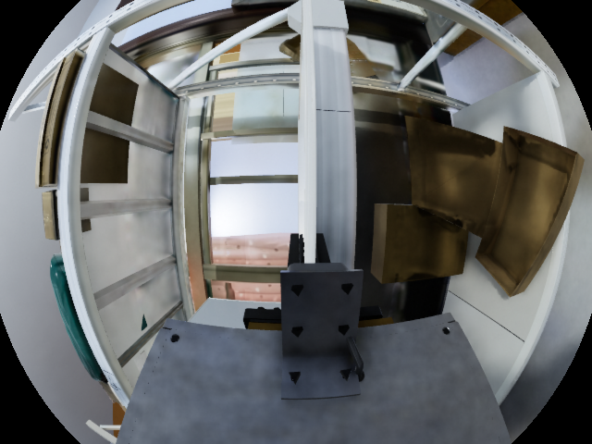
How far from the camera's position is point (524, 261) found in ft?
1.07

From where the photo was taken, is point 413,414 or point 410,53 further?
point 410,53

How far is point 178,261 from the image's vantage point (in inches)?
23.91

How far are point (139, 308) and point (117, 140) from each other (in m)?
0.42

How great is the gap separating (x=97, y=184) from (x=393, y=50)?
1.21 metres

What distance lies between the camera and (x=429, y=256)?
0.59 meters

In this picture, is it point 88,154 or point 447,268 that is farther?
point 447,268

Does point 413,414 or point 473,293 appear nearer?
point 413,414

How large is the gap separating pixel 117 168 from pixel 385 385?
0.56m

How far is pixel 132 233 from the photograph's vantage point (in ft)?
1.39

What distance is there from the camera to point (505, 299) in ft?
1.23

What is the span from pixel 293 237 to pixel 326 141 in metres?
0.10

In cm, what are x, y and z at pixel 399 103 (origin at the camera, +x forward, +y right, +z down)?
(73.6, 43.9, -50.5)

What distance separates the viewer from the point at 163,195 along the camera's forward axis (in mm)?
564

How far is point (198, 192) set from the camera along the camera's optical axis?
0.80 metres

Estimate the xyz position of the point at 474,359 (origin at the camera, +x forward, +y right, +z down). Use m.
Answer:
(0.055, 0.077, 0.059)

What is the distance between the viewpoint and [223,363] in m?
0.07

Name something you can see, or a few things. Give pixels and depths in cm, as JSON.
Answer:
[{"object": "white rack", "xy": [129, 252], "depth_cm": 41.0}, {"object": "open brown box", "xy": [511, 207], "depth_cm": 37.8}, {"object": "small brown carton", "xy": [55, 213], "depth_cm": 19.2}, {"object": "teal package", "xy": [58, 258], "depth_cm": 22.1}]
